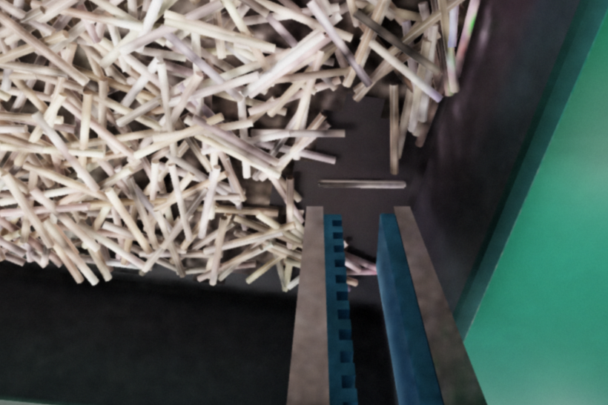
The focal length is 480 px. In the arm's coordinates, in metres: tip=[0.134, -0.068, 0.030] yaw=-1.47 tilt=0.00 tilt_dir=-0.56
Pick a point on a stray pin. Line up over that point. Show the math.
Stray pin: at (353, 183)
Spot straight below the gripper: (347, 166)
Offset right in the image ≈ 0.002 m
Offset up in the image ≈ -0.004 m
Image right, in the arm's axes = (cos(yaw), sin(yaw)) = (cos(-1.47), sin(-1.47)) = (0.101, -0.995)
Image up, in the arm's axes = (-sin(yaw), cos(yaw)) = (0.995, 0.101)
Move = offset right × image right + offset up × image up = 0.002 × (0.101, -0.995) + (-0.004) × (0.995, 0.101) = (-0.004, -0.002) m
New position = tip + move = (0.134, -0.068) + (-0.004, -0.002) = (0.130, -0.070) m
Length of the move = √((-0.004)² + (-0.002)²) = 0.004 m
Lined up before moving (within 0.02 m)? 0.004 < 0.02, so yes
